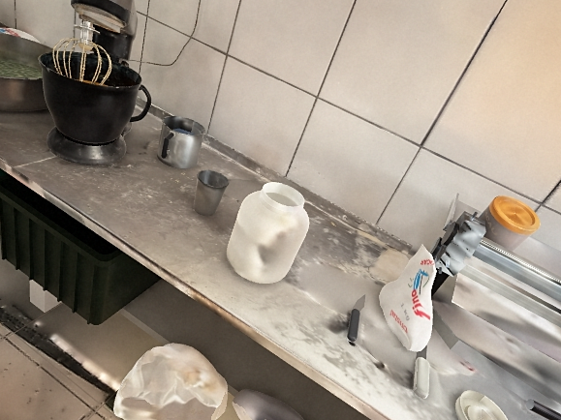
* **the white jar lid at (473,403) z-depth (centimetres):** 72.5
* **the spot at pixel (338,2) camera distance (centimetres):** 95.2
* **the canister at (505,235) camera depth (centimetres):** 79.7
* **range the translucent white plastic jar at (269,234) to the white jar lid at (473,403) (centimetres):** 51.7
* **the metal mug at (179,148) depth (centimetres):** 104.7
